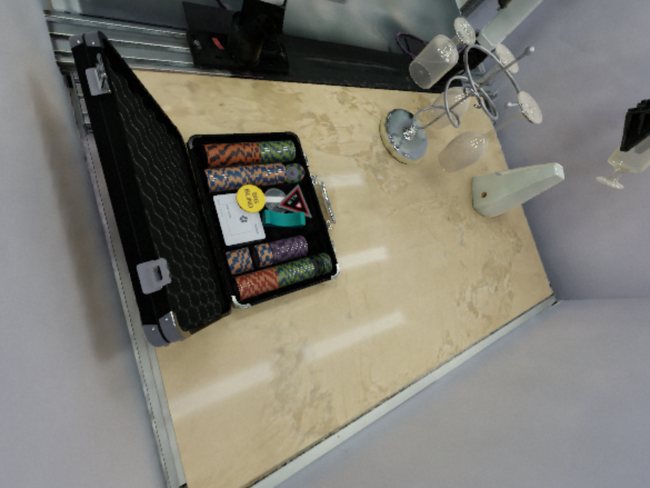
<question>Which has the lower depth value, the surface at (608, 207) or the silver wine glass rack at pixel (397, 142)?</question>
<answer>the silver wine glass rack at pixel (397, 142)</answer>
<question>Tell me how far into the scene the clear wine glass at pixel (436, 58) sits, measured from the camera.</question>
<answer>~58.0 cm</answer>
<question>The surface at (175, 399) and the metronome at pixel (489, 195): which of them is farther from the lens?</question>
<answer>the metronome at pixel (489, 195)</answer>
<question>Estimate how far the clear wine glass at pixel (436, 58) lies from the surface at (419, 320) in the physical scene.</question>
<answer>~55.1 cm</answer>
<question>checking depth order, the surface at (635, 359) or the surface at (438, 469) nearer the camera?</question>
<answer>the surface at (438, 469)</answer>
